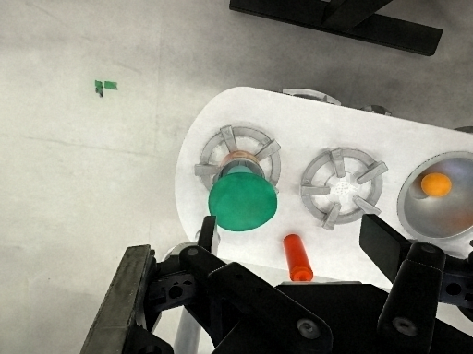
The axial distance from the jaws to the red bottle at (x=297, y=260) is 18.7 cm.
The axial distance from the jaws to the green ball at (x=229, y=197) is 7.2 cm.
The axial distance from the jaws to the orange ball at (x=438, y=180) is 28.5 cm.
